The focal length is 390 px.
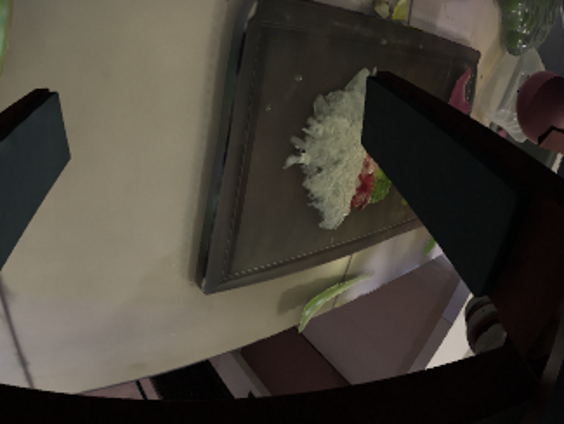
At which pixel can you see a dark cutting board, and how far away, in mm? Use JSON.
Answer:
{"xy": [280, 89], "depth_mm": 229}

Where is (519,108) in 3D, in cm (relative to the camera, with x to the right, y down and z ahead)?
(19.7, -7.3, 27.4)

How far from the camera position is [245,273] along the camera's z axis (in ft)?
0.972

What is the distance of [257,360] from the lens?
5.669ft

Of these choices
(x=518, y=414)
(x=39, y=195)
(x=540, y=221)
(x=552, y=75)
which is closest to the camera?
(x=518, y=414)

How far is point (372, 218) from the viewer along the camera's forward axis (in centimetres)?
36.7

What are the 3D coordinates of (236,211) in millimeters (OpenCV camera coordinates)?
(-30, -1, 258)

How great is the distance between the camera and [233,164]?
0.771 ft

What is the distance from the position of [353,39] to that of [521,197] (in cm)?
23.3

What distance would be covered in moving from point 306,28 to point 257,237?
0.477ft

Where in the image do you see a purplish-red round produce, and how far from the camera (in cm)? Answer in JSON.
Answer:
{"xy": [537, 115], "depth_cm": 25.7}

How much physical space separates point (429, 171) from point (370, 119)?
1.21 inches

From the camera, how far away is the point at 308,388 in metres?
1.454

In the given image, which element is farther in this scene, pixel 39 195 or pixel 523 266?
pixel 39 195

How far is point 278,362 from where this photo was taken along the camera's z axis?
1.594m

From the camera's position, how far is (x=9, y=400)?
2.0 centimetres

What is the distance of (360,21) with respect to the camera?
0.243 meters

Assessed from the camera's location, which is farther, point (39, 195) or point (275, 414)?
point (39, 195)

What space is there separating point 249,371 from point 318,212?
65.88 inches
